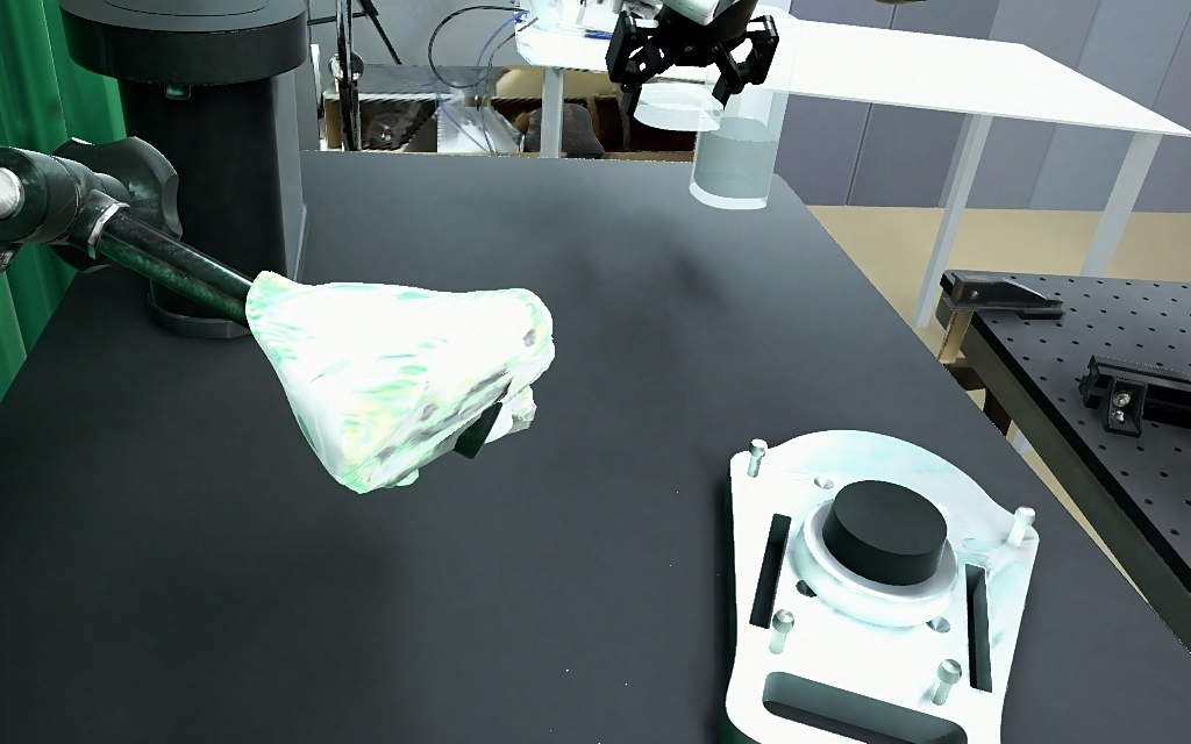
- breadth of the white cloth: 11 centimeters.
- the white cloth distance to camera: 38 centimeters.
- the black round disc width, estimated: 9 centimeters.
